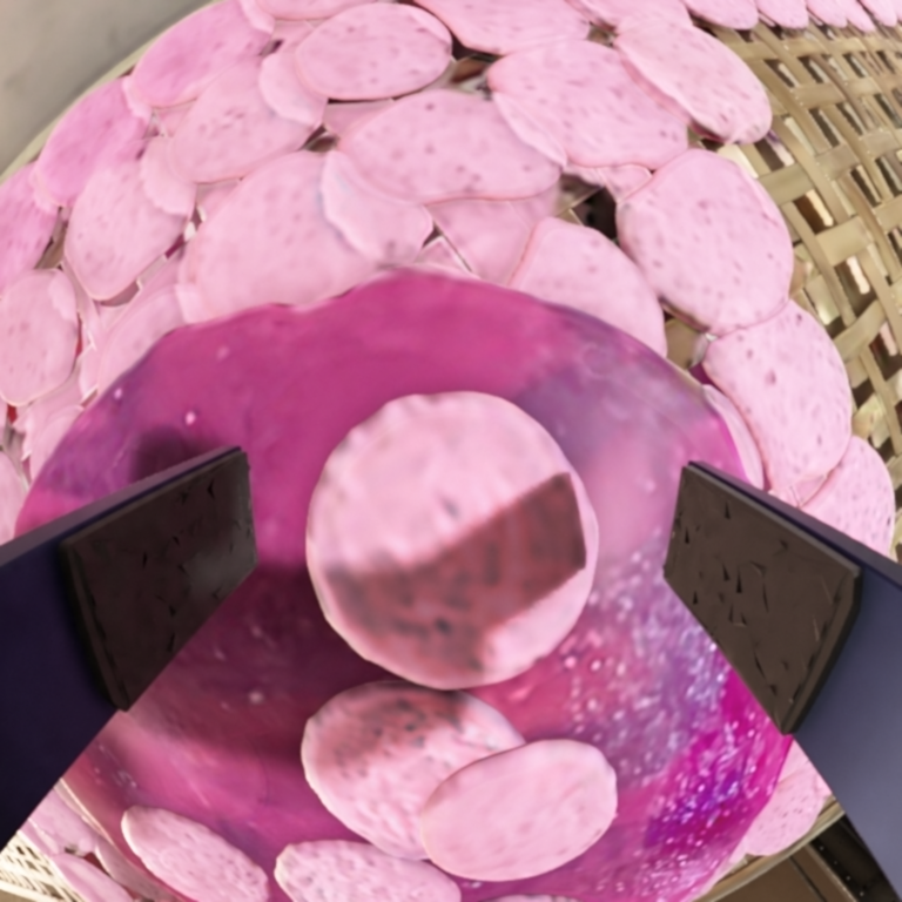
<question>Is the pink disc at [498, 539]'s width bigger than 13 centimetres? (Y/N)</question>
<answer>N</answer>
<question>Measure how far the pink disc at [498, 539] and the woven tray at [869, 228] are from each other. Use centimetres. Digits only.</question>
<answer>24.7</answer>
